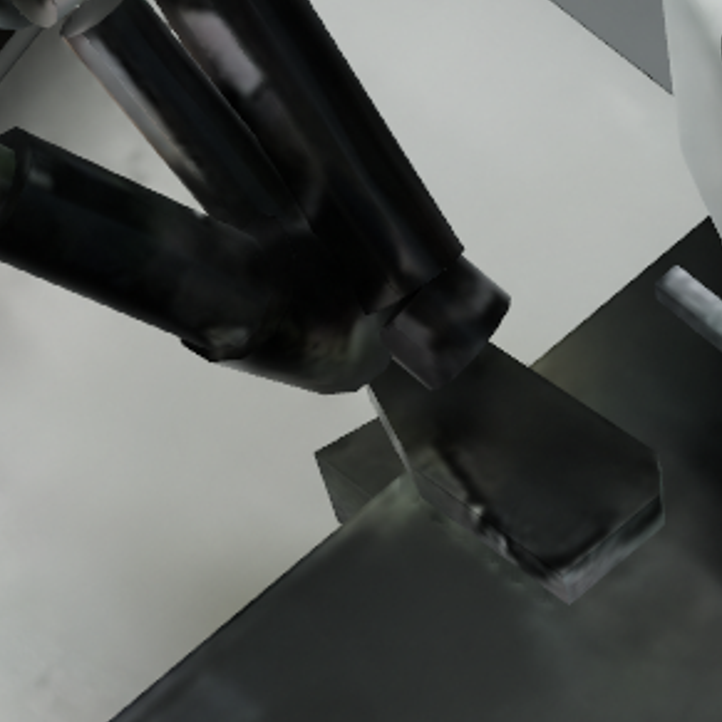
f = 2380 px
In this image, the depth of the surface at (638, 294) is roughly 0.5 metres.
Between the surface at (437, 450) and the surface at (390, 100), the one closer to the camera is the surface at (437, 450).
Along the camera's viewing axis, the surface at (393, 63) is 1.5 metres out.
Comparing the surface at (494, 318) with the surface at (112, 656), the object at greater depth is the surface at (112, 656).
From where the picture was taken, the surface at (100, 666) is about 1.3 metres away.
